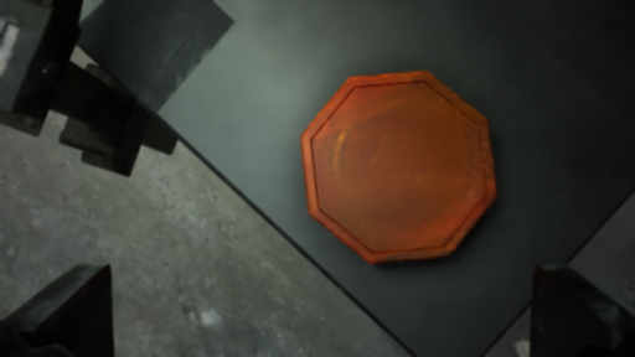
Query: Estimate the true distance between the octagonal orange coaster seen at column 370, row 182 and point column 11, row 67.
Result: That's roughly 0.115m.
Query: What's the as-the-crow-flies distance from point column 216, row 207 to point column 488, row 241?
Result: About 0.880m apart.
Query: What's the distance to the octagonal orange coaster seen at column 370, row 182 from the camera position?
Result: Roughly 0.229m.
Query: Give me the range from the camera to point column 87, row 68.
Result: It's 0.273m away.
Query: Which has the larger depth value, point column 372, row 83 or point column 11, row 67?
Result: Farther: point column 372, row 83
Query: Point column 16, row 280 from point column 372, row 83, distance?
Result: approx 1.005m
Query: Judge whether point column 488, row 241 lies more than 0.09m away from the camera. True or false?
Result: True
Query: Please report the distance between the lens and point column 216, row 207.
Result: It's about 1.087m away.
